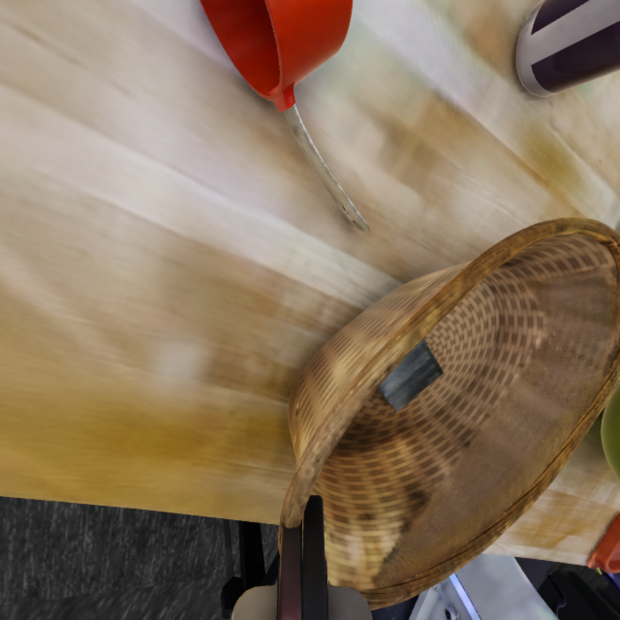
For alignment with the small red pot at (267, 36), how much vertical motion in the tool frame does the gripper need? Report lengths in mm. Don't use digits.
up: one hundred eighty-eight millimetres
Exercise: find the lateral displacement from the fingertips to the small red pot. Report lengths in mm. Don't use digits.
left: seventeen millimetres
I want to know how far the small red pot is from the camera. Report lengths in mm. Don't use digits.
one hundred thirty-two millimetres
